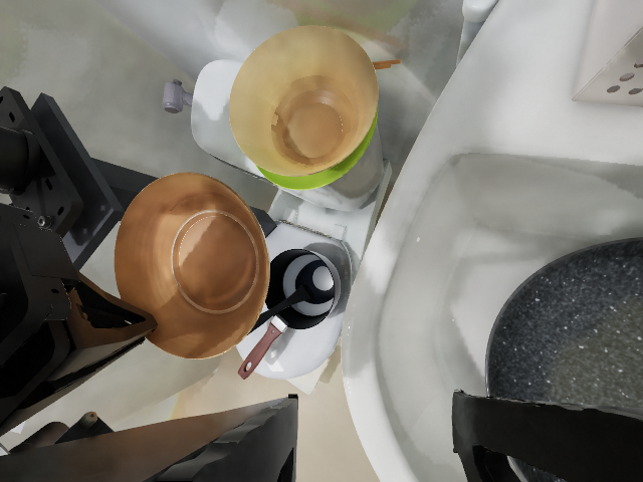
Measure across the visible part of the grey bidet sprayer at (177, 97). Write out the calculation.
Physical span ≈ 7.0 cm
Edges: (175, 113), (180, 81)
Span in pixels = √((180 - 175)² + (113 - 81)²) = 32 px
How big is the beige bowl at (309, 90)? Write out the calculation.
Physical span ≈ 17.6 cm
Edges: (247, 157), (359, 44)
Span in pixels = √((359 - 247)² + (157 - 44)²) = 159 px
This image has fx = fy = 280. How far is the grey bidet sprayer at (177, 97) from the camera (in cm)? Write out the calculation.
Distance = focal length × physical span / span in pixels = 280 × 7.0 / 32 = 61.2 cm
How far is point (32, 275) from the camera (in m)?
0.104
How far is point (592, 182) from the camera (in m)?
0.190
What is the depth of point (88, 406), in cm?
73.9
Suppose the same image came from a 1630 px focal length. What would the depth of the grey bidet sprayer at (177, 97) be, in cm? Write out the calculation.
Distance = focal length × physical span / span in pixels = 1630 × 7.0 / 32 = 356.6 cm
